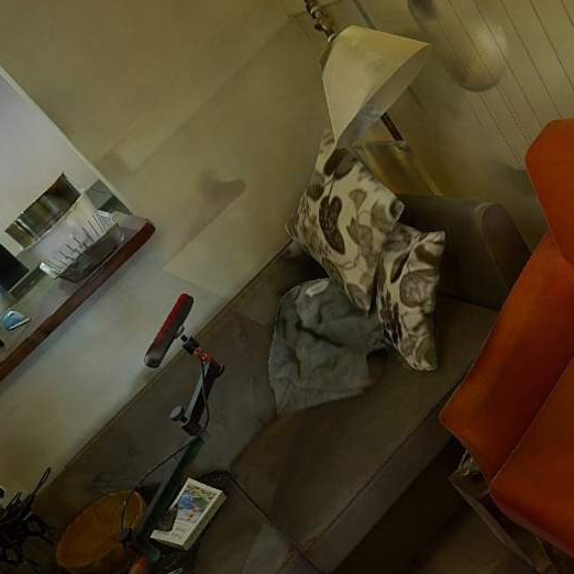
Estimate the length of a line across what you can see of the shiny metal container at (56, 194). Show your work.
Physical size ≈ 22.8 cm
Opposite edges: (16, 240), (73, 183)
Apparent size = √((73 − 16)² + (240 − 183)²) = 81 px
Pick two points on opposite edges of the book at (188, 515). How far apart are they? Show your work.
Physical size ≈ 19.6 cm
Opposite edges: (169, 545), (208, 486)
Apparent size = √((208 − 169)² + (545 − 486)²) = 71 px
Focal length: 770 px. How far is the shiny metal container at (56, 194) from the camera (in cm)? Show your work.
Depth = focal length × physical size ÷ apparent size = 770 × 22.8 ÷ 81 = 216.7 cm
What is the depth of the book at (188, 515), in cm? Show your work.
Depth = focal length × physical size ÷ apparent size = 770 × 19.6 ÷ 71 = 212.6 cm
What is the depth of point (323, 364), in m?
2.259
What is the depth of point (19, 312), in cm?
236.2
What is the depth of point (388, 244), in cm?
209.7
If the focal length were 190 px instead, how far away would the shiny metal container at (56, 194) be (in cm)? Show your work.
Depth = focal length × physical size ÷ apparent size = 190 × 22.8 ÷ 81 = 53.5 cm
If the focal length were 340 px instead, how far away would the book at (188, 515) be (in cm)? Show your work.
Depth = focal length × physical size ÷ apparent size = 340 × 19.6 ÷ 71 = 93.9 cm
